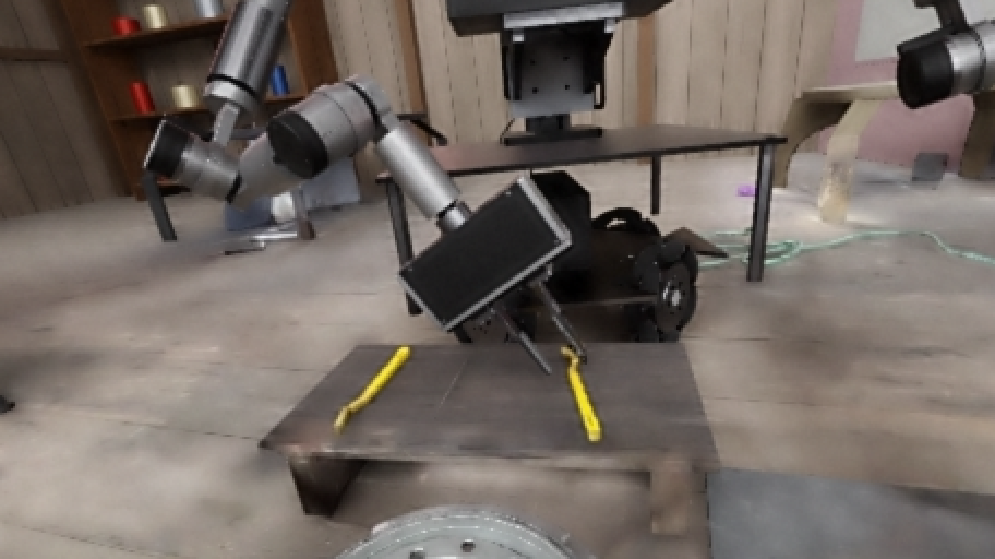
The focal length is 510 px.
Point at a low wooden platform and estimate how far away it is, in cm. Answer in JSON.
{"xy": [675, 426], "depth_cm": 48.4}
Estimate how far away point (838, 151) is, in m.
1.34
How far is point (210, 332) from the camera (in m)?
1.09
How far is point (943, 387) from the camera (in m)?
0.65
